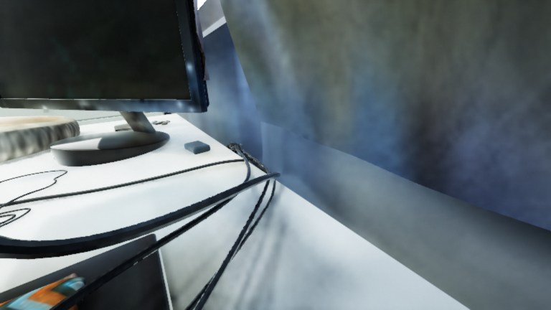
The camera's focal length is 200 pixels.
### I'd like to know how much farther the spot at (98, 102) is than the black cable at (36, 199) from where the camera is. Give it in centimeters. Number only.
12

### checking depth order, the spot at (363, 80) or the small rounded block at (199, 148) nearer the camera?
spot at (363, 80)

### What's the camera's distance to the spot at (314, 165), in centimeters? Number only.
30

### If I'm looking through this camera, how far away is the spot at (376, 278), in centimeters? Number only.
14

